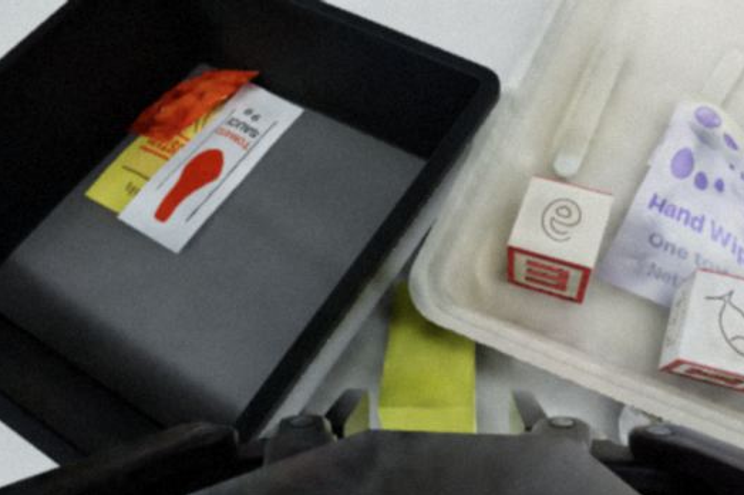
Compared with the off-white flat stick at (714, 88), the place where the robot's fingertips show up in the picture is lower.
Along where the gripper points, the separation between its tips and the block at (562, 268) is 3 cm.
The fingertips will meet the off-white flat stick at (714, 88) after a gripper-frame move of 12 cm to the right, 12 cm up and 9 cm forward.
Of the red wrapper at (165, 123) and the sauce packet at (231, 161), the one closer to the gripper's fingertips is the sauce packet.
